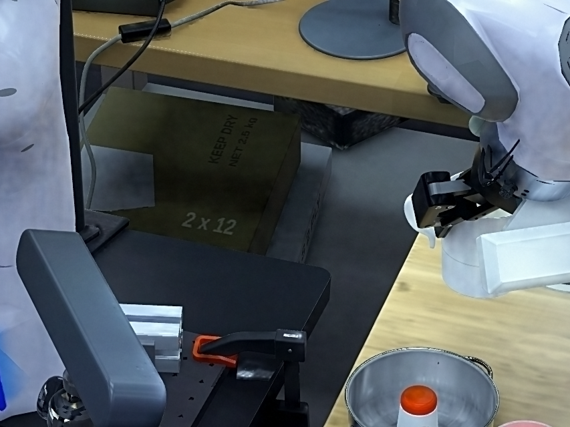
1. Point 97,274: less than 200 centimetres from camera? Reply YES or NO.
YES
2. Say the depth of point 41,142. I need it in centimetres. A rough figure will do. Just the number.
147
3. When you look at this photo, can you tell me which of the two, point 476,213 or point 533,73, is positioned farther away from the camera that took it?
point 476,213
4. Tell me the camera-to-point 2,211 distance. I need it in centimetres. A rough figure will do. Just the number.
151
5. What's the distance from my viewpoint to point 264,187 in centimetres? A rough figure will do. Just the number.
286
